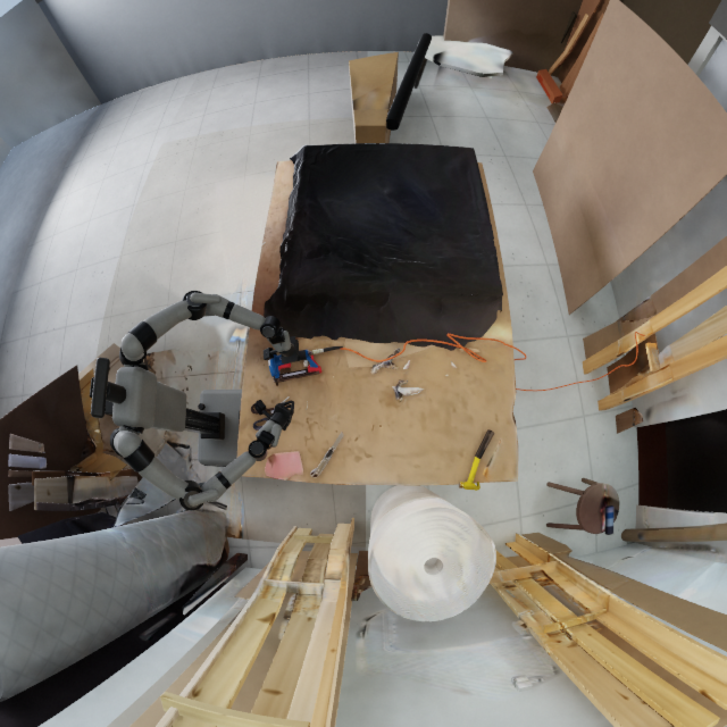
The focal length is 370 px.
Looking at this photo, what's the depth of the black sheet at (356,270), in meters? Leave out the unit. 1.52
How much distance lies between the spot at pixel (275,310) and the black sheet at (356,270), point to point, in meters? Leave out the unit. 0.39
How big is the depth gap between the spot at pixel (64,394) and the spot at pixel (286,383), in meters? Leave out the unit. 0.38
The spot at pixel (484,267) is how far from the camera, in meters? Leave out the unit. 1.50
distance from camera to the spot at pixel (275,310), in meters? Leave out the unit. 1.55
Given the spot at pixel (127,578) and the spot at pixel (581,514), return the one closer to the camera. spot at pixel (127,578)
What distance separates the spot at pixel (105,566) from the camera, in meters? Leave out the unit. 0.99
